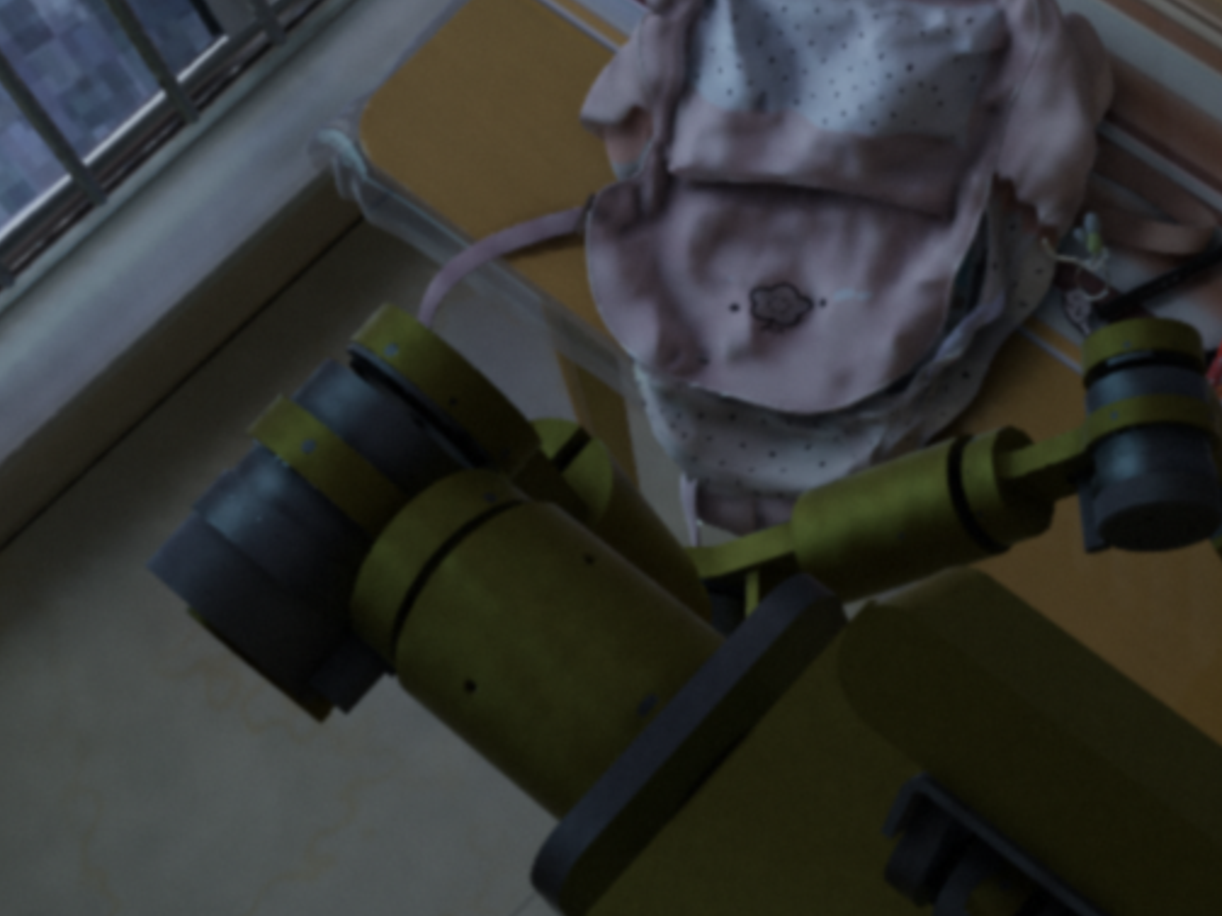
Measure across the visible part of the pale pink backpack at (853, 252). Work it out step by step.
Actual span ≈ 35.4 cm
Endpoints: (614, 56), (988, 363)
Span in pixels = √((988 − 614)² + (363 − 56)²) = 484 px
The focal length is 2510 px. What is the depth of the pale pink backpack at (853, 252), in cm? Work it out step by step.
Depth = focal length × actual span ÷ span in pixels = 2510 × 35.4 ÷ 484 = 183.6 cm
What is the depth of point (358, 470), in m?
1.054
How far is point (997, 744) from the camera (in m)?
0.723
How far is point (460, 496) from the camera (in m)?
1.050
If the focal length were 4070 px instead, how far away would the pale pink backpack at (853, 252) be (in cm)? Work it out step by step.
Depth = focal length × actual span ÷ span in pixels = 4070 × 35.4 ÷ 484 = 297.7 cm
